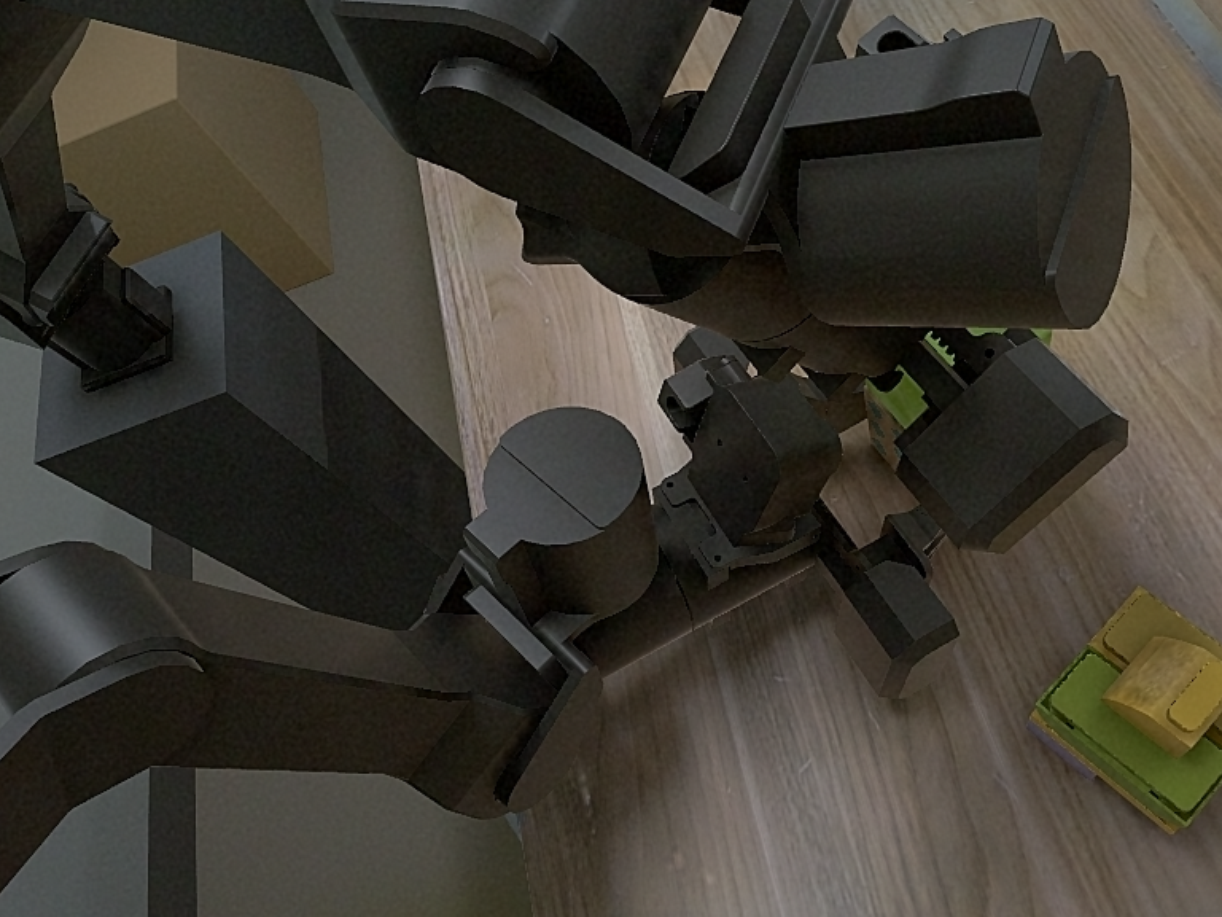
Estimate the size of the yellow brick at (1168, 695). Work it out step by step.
Physical size ≈ 3.8 cm
Edge pixels: (1139, 730), (1206, 651)
Apparent size = √((1206 - 1139)² + (730 - 651)²) = 104 px
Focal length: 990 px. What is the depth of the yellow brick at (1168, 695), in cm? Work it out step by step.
Depth = focal length · physical size / apparent size = 990 · 3.8 / 104 = 36.2 cm
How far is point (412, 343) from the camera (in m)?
1.750
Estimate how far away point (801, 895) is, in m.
0.419
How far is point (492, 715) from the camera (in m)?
0.353
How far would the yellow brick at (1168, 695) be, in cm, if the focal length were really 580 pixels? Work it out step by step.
Depth = focal length · physical size / apparent size = 580 · 3.8 / 104 = 21.2 cm
